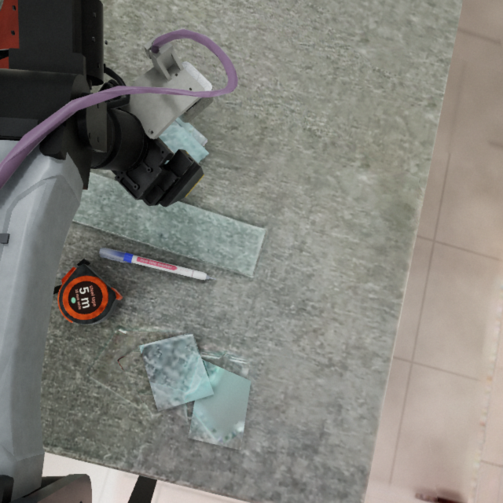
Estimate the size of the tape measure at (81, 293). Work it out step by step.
True size ≈ 7.1 cm
Opposite edges: (64, 276), (106, 319)
Apparent size = sqrt((106 - 64)^2 + (319 - 276)^2) = 60 px
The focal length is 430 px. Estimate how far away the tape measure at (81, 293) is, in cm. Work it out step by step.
Distance = focal length * true size / apparent size = 430 * 7.1 / 60 = 50.9 cm
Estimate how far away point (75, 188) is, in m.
0.26
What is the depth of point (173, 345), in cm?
53.1
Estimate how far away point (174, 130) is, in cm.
52.2
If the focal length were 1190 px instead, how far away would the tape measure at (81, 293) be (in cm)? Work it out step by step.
Distance = focal length * true size / apparent size = 1190 * 7.1 / 60 = 140.8 cm
